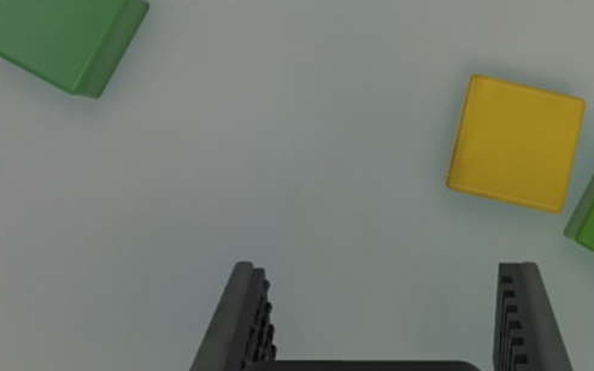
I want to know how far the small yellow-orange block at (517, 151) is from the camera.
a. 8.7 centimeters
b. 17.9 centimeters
b
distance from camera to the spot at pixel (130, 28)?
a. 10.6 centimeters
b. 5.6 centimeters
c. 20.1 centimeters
c
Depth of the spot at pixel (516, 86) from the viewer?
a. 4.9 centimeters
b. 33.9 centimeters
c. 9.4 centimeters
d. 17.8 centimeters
d
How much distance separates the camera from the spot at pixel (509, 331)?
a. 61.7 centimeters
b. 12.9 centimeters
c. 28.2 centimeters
b
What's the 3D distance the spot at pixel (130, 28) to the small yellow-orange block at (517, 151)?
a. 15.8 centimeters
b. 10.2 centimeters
b
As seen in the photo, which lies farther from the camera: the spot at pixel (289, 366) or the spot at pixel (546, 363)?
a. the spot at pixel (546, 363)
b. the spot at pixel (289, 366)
a
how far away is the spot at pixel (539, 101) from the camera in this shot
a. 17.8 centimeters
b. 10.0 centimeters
a
